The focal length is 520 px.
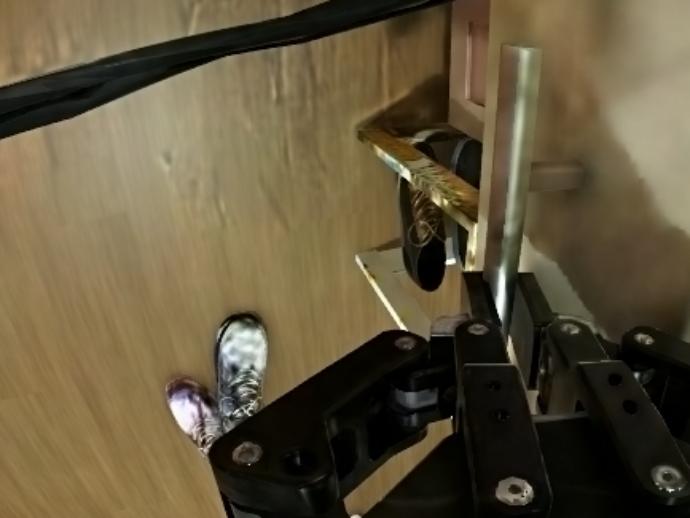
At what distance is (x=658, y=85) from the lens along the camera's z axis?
0.107m

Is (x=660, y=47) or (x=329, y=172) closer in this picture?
(x=660, y=47)

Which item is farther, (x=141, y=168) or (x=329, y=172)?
(x=329, y=172)

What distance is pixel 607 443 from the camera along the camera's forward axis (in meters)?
0.078

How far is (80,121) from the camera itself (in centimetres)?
77.6

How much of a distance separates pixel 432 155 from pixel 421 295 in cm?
39.6

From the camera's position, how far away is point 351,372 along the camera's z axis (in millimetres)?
109

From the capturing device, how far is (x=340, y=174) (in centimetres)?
96.0

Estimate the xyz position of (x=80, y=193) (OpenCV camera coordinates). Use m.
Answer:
(-0.466, -0.114, 0.830)

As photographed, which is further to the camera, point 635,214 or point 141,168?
point 141,168

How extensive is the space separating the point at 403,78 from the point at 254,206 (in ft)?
1.171

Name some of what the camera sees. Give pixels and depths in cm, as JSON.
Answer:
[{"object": "grey sneaker", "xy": [246, 381], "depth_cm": 102.3}]

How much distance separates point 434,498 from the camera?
7.7 cm

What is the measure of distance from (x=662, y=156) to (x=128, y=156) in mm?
861

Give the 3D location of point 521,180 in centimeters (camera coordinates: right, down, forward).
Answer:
(4.8, -2.2, 13.4)

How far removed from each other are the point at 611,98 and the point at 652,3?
0.099 feet

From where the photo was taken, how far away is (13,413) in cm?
97.4

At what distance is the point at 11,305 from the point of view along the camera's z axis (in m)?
0.874
